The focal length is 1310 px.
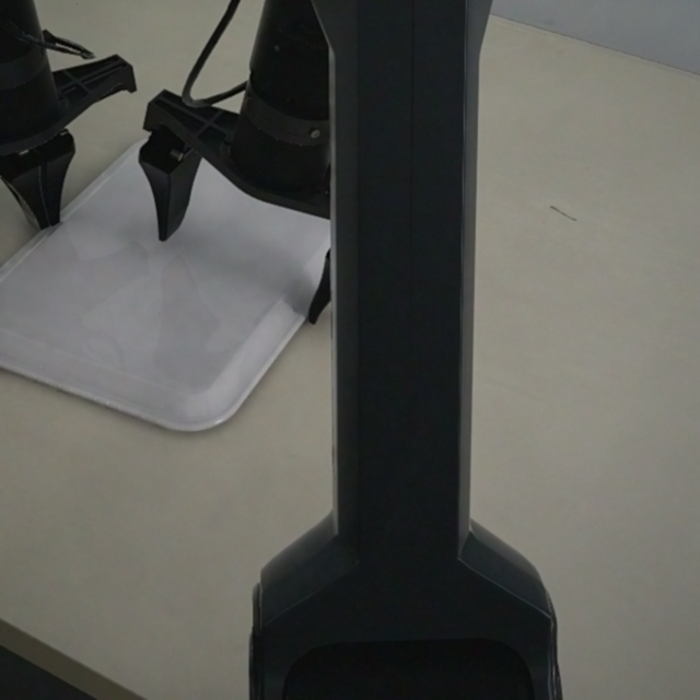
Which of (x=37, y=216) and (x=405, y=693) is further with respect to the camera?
(x=37, y=216)

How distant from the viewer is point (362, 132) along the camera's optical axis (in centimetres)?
35.9

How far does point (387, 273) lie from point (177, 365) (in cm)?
40.1

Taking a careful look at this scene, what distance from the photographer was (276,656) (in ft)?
1.298

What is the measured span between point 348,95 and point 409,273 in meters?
0.052

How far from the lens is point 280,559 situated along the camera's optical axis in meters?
0.417

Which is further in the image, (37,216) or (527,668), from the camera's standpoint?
(37,216)

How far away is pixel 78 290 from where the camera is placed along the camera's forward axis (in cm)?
80.0

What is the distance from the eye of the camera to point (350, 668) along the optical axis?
403 mm

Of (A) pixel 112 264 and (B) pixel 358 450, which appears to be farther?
(A) pixel 112 264

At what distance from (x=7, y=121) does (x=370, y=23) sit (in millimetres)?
478

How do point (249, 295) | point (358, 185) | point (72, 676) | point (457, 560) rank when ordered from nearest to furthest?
point (358, 185)
point (457, 560)
point (72, 676)
point (249, 295)

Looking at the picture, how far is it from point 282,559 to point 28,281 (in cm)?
44.0

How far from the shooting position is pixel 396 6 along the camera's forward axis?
35.1 centimetres

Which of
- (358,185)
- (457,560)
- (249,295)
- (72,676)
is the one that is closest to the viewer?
(358,185)

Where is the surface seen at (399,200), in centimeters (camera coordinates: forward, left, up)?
(36.4, -1.4, 4.1)

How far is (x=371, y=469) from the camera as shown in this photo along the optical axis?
383mm

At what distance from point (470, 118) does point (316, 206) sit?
0.376 meters

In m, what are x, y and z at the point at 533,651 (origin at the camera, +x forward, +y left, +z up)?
(0.401, -0.056, -0.092)

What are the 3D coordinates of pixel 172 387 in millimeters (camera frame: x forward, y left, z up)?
(740, 100, -21)

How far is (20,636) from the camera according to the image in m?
0.636

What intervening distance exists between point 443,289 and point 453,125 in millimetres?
46

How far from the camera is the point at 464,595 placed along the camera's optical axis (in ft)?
1.296
